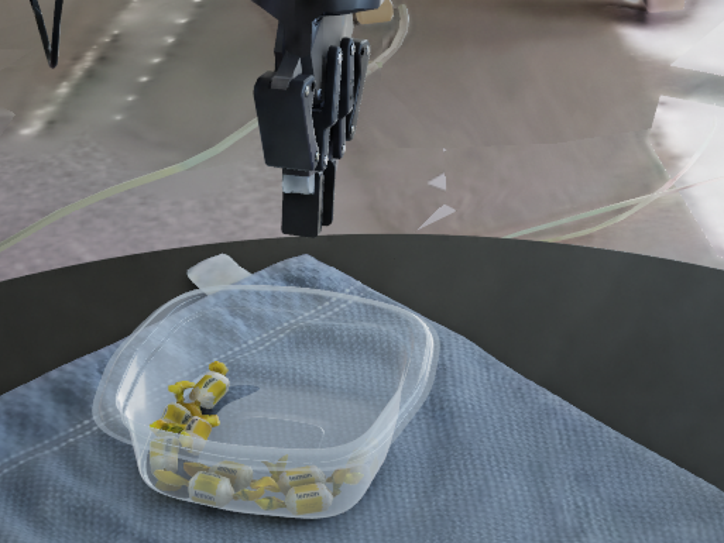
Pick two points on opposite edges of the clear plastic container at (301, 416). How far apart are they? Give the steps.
Real size: about 17.3 cm
Edge pixels: (106, 366), (405, 425)
Size in pixels = sqrt((405 - 106)^2 + (425 - 366)^2) = 305 px
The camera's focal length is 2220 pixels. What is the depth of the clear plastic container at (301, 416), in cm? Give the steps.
Depth = focal length * real size / size in pixels = 2220 * 17.3 / 305 = 125.9 cm
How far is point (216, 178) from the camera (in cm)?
303.4
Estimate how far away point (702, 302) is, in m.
1.335
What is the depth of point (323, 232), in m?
2.893
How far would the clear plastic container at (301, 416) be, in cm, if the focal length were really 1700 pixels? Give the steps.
Depth = focal length * real size / size in pixels = 1700 * 17.3 / 305 = 96.4 cm
